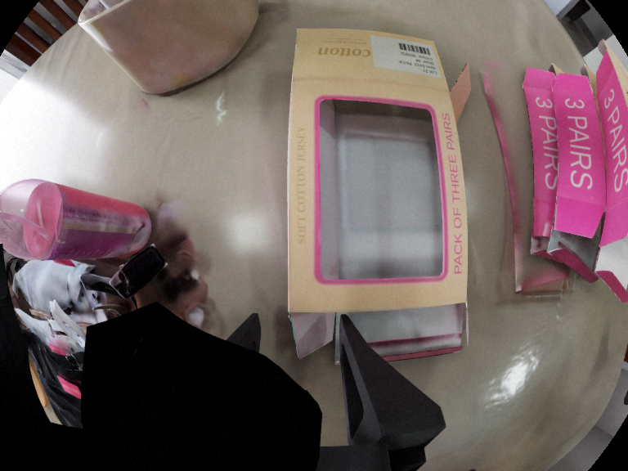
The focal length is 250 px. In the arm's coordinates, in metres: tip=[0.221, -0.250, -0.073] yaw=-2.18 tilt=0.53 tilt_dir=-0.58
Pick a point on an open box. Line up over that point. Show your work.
Open box: pixel (356, 177)
Where the gripper would land: (302, 310)
Offset right in the picture ≈ 0.027 m
Offset up in the picture ≈ 0.073 m
Picture right, in the arm's axes = (cos(yaw), sin(yaw)) = (cos(-2.18), sin(-2.18)) = (-0.572, -0.820)
Picture up, in the arm's axes = (-sin(yaw), cos(yaw)) = (0.820, -0.572)
Move = offset right · picture right + offset up · picture up = 0.027 · (-0.572, -0.820) + 0.073 · (0.820, -0.572) = (0.044, -0.064) m
New position = tip + move = (0.221, -0.250) + (0.044, -0.064) = (0.265, -0.314) m
Length of the move = √(0.044² + (-0.064)²) = 0.078 m
Lined up before the move (within 0.02 m)? 0.078 ≥ 0.02, so no
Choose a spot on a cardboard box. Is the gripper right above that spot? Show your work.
Cardboard box: pixel (582, 186)
Where the gripper would land: (302, 310)
Offset right in the picture ≈ 0.217 m
Offset up in the picture ≈ 0.083 m
Picture right, in the arm's axes = (cos(yaw), sin(yaw)) = (cos(-2.18), sin(-2.18)) = (-0.572, -0.820)
Picture up, in the arm's axes = (-sin(yaw), cos(yaw)) = (0.820, -0.572)
Move = offset right · picture right + offset up · picture up = 0.217 · (-0.572, -0.820) + 0.083 · (0.820, -0.572) = (-0.056, -0.225) m
New position = tip + move = (0.221, -0.250) + (-0.056, -0.225) = (0.165, -0.475) m
Length of the move = √((-0.056)² + (-0.225)²) = 0.232 m
Lined up (within 0.02 m)? 0.232 ≥ 0.02, so no
